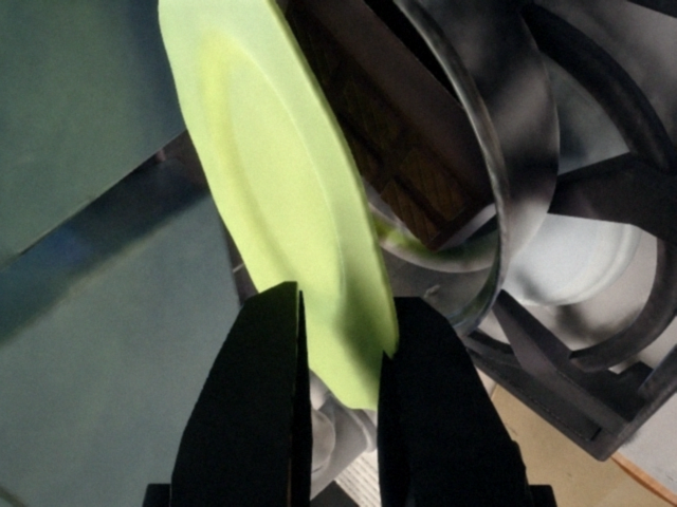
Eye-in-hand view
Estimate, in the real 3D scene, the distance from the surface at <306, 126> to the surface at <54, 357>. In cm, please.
13.9 cm
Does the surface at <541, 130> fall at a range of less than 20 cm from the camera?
Yes
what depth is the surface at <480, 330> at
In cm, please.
19.7 cm
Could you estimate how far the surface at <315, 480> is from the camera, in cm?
34.3 cm
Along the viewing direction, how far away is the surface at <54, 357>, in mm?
178 mm
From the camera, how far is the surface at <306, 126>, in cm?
8.3 cm
